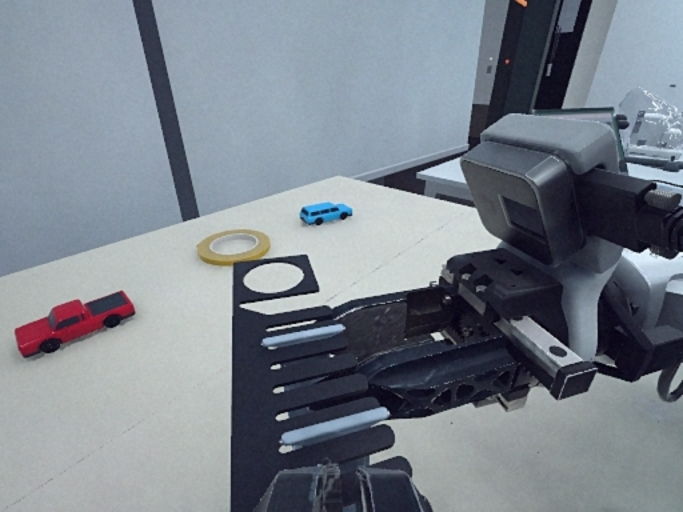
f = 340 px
I need the approach-axis distance from the fingertips to the black stand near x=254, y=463. Round it. Tell me briefly.
Answer:
Looks like 1 centimetre.
Along the approach direction, how far must the gripper still advance to reach the red toy car near x=50, y=332? Round it. Answer in a sentence.
Answer:
The red toy car near x=50, y=332 is 28 centimetres ahead.
need the TCP aimed at the point at x=292, y=330, camera frame up or down? Answer in a sentence.
Answer:
Move up in the image.
Along the gripper's pointing direction, how far is the fingertip plane from the point at x=260, y=424? Round it. Tell me briefly.
Answer:
Estimated 2 centimetres.
